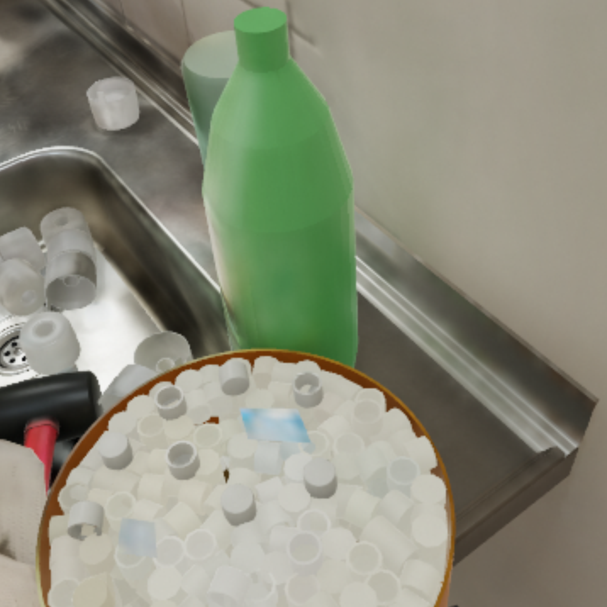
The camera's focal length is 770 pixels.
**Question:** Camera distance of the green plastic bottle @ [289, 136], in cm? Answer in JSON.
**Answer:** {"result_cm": 40.9}

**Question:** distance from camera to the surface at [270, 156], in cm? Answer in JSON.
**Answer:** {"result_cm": 41.2}

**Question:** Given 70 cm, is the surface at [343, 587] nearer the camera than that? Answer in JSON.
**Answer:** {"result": true}

